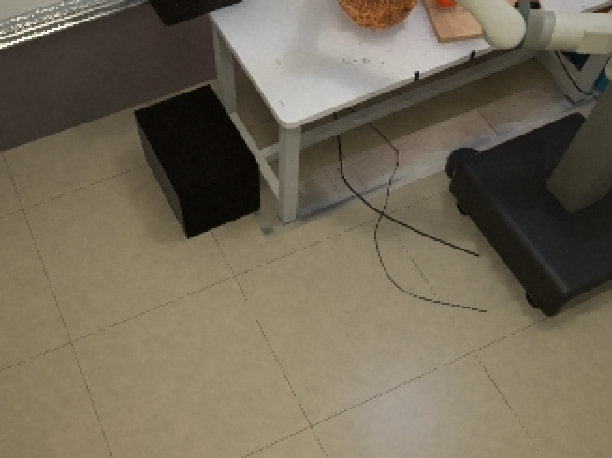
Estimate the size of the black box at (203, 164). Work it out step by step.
Physical size ≈ 48.7 cm
Edges: (170, 97), (231, 220)
Size in pixels = √((231 - 170)² + (220 - 97)²) = 137 px
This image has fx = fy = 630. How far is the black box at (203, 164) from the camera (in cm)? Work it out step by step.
Depth = focal length × physical size / size in pixels = 630 × 48.7 / 137 = 223.9 cm
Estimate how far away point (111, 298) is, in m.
2.211
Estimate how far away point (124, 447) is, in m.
1.981
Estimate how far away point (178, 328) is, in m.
2.158
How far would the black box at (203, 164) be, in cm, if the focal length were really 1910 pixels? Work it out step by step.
Depth = focal length × physical size / size in pixels = 1910 × 48.7 / 137 = 679.0 cm
